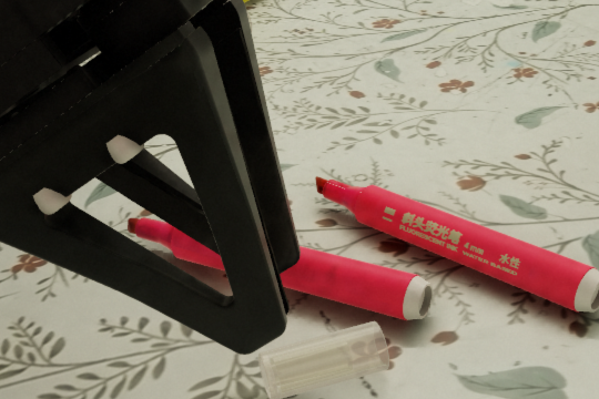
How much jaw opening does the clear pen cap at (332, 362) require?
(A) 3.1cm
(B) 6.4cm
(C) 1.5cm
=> C
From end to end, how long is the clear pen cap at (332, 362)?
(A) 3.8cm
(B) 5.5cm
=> A
